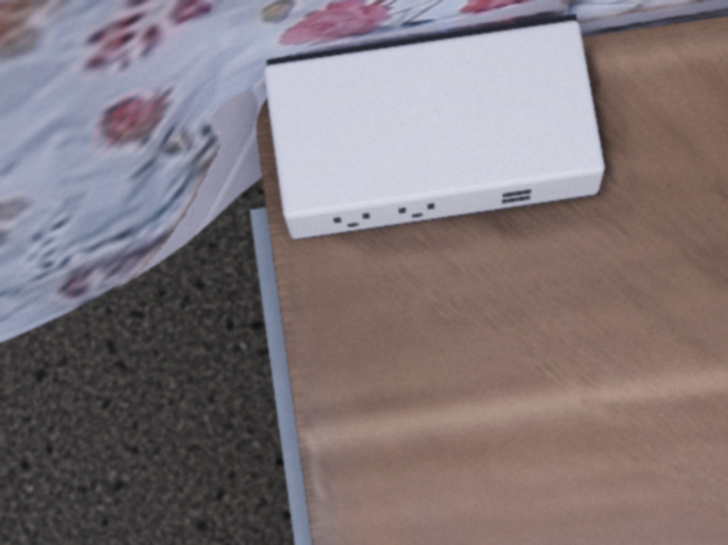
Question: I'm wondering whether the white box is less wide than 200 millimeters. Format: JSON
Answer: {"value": true}

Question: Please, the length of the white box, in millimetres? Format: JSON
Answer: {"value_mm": 141}

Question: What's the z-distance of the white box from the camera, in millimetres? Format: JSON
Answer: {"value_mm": 863}

